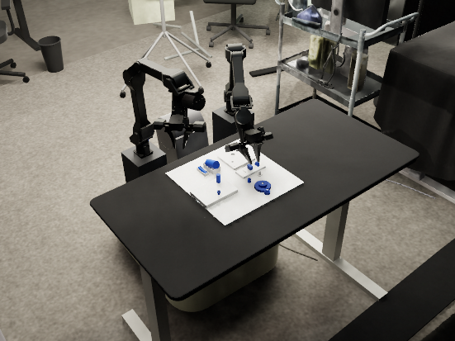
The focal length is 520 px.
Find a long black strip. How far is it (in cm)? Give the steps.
Pixel: (443, 286)
Opposite edges: (410, 274), (440, 311)
Size in the image = √((440 - 410)² + (311 - 274)²) = 48 px
Actual size ≈ 23.4 cm
Depth = focal length · actual size / size in the image = 520 · 23.4 / 48 = 253.5 cm
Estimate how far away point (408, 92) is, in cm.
292.3
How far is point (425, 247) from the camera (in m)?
2.764
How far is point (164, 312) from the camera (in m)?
2.035
